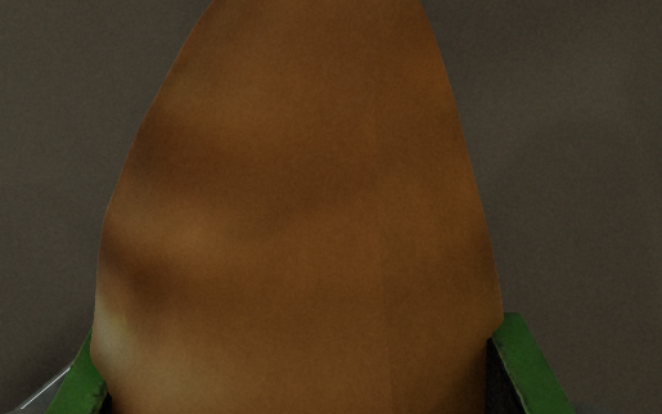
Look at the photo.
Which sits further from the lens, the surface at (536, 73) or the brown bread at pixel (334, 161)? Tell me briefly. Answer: the surface at (536, 73)
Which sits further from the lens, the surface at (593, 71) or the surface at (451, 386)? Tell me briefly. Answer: the surface at (593, 71)
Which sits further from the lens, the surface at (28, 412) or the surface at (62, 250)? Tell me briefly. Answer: the surface at (62, 250)
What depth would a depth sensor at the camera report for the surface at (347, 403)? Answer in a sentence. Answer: It's 12.3 cm away.
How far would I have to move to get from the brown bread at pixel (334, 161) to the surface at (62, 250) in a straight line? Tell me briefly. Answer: ~18.4 cm
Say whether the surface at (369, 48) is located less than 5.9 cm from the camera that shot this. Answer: no
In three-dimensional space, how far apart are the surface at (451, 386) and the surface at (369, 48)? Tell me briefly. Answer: Best guess: 5.5 cm.
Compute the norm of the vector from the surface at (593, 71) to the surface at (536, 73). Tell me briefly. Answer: Around 1.4 cm, point to point.
